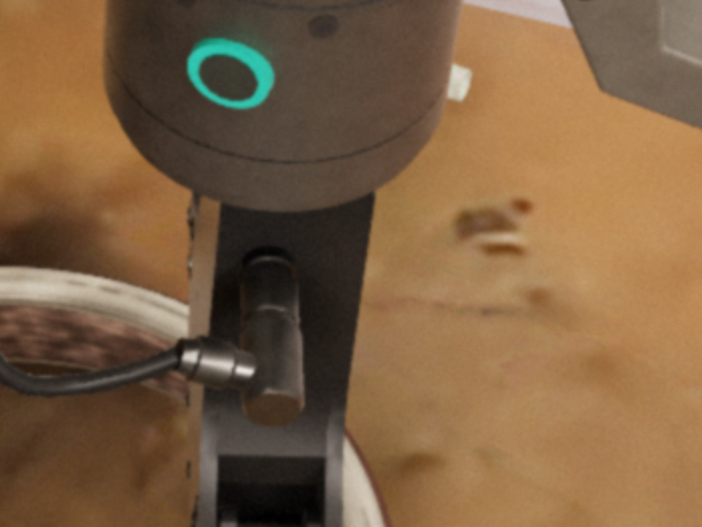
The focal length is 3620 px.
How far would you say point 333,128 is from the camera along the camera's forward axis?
567mm

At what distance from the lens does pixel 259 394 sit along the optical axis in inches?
22.82

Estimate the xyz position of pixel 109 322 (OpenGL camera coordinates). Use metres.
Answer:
(-0.049, -0.012, -0.744)

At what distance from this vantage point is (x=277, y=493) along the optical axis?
650mm

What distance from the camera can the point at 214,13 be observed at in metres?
0.549

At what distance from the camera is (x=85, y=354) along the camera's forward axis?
755 millimetres

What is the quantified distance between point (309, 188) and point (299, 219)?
0.017 m

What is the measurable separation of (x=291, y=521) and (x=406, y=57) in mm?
124

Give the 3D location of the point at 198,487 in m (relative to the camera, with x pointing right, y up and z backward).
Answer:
(-0.027, -0.039, -0.633)

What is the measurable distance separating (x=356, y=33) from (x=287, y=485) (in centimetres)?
12.3

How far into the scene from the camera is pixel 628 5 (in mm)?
558

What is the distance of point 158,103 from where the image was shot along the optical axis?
1.877ft

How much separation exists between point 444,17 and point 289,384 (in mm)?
64

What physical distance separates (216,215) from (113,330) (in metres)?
0.149

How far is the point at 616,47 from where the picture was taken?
1.855 feet

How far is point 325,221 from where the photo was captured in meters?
0.594

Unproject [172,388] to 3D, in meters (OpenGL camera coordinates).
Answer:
(-0.037, -0.026, -0.752)
